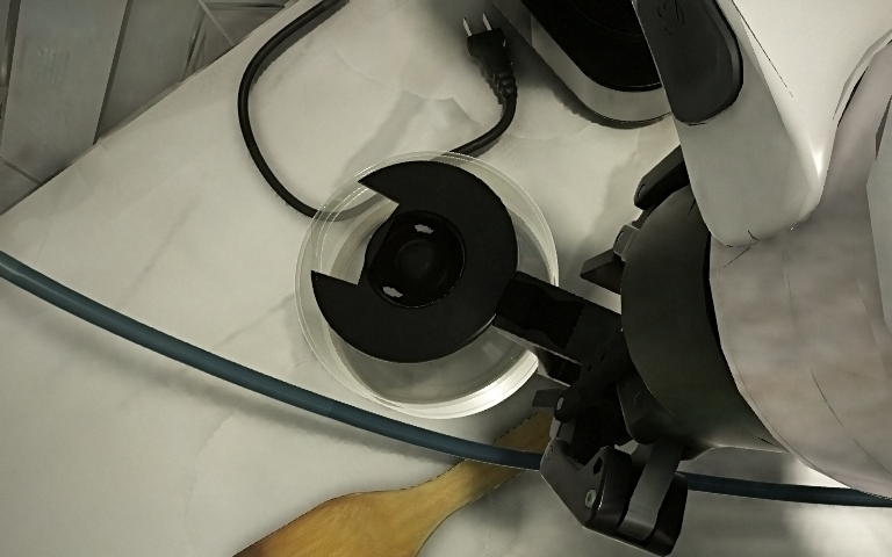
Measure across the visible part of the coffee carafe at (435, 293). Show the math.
True size ≈ 12.7 cm
Opposite edges: (348, 178), (512, 393)
Size in pixels = √((512 - 348)² + (393 - 178)²) = 270 px
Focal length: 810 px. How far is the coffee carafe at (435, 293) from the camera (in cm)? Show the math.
Depth = focal length × true size / size in pixels = 810 × 12.7 / 270 = 38.1 cm
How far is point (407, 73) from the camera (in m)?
0.49
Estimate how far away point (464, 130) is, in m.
0.47
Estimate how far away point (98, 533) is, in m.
0.44
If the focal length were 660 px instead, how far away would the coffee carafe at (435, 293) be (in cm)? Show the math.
Depth = focal length × true size / size in pixels = 660 × 12.7 / 270 = 31.0 cm
